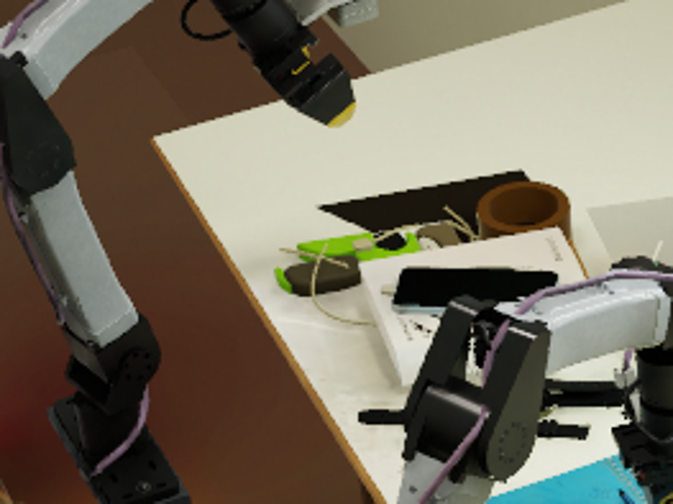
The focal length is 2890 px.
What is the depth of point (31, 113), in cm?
256.3
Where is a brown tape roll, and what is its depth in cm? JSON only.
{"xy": [505, 218], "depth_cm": 313.3}
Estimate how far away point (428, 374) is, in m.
2.327
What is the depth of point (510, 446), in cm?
231.2
